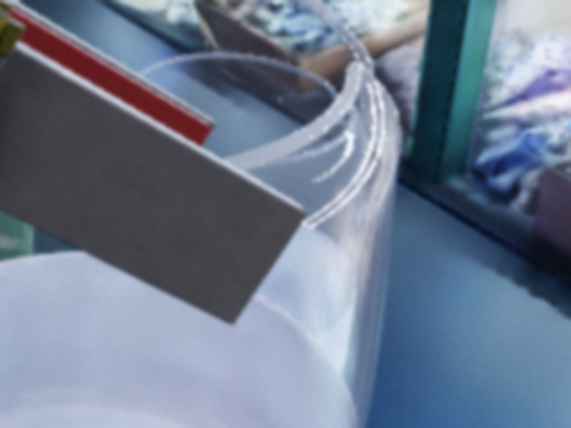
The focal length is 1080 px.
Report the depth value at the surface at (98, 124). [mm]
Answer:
164
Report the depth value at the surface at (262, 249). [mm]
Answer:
182
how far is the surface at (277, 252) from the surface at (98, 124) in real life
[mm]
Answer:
39
